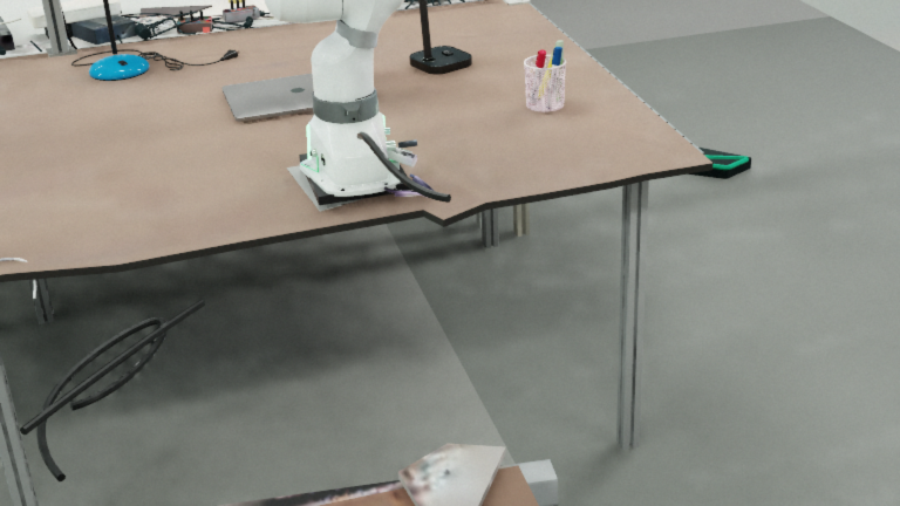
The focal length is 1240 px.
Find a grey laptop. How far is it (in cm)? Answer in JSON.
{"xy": [252, 96], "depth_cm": 269.7}
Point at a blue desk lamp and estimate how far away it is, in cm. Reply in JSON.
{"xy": [130, 63], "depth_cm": 290.0}
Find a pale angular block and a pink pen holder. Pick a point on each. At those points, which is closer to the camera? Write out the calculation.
Pale angular block: at (474, 465), depth ≈ 154.1 cm
Pink pen holder: at (543, 106), depth ≈ 261.3 cm
Comparison: 154.1 < 261.3
Answer: pale angular block
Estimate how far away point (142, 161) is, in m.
2.447
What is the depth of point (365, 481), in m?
2.670
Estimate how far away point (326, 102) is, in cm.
222.7
